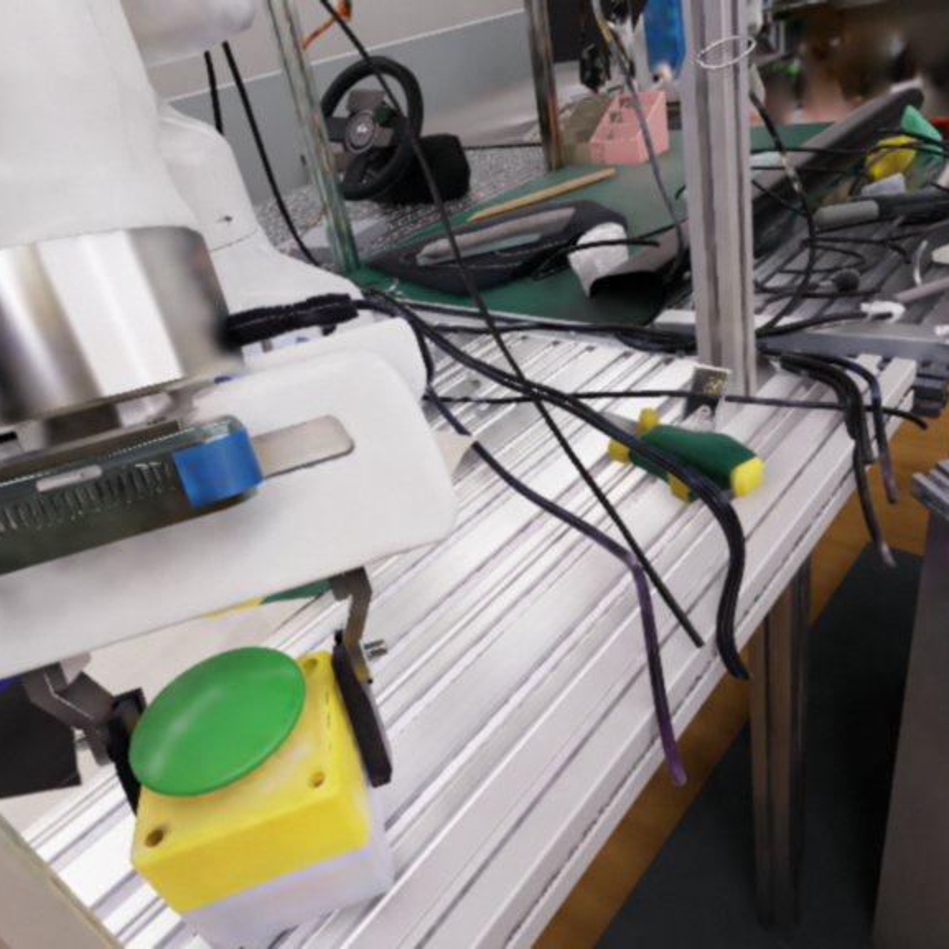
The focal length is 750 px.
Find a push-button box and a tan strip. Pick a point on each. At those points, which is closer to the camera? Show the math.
Push-button box: pixel (285, 803), depth: about 24.7 cm
Tan strip: pixel (590, 178), depth: about 137.0 cm
Comparison: 24.7 < 137.0
Closer to the camera: push-button box
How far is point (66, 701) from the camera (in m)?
0.262
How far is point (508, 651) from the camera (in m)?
0.386
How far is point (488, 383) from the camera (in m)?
0.657
